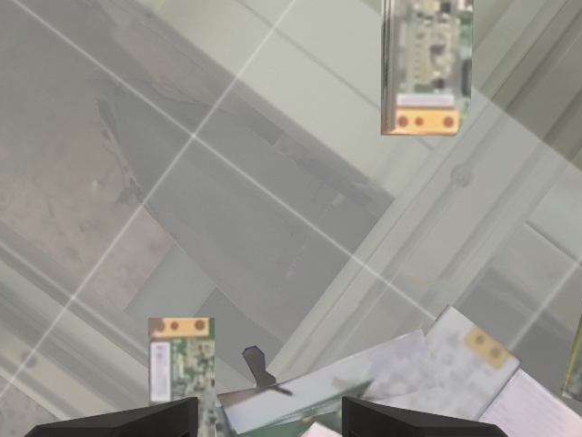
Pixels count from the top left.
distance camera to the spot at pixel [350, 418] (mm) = 134
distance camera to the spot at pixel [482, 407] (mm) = 206
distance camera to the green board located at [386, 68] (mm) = 194
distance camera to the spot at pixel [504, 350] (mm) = 207
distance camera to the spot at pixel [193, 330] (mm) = 201
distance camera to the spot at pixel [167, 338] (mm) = 200
